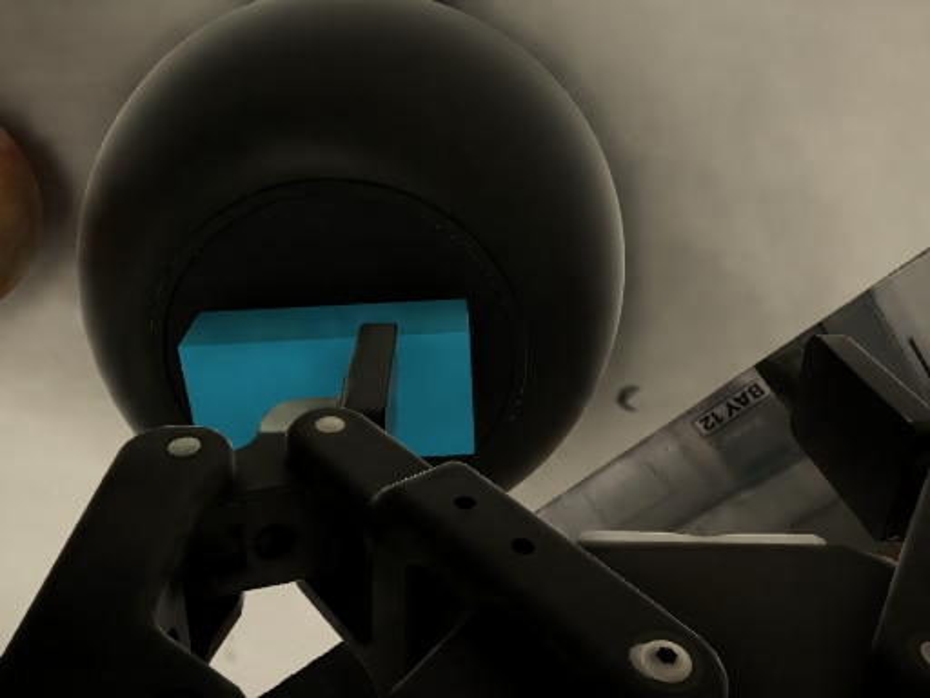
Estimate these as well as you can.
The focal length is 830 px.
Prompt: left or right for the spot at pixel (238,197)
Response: Left.

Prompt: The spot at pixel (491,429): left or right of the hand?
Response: Left.

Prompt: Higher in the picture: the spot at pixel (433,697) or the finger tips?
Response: The finger tips.

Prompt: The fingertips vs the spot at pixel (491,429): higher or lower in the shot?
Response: Higher.

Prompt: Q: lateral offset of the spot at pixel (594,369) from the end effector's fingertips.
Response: 1.3 cm right.

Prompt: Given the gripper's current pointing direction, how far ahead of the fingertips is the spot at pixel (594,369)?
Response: 5.6 cm.

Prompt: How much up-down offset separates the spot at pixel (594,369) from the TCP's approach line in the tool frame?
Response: 3.2 cm down.

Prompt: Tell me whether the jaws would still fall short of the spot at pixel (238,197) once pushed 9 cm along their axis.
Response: No.

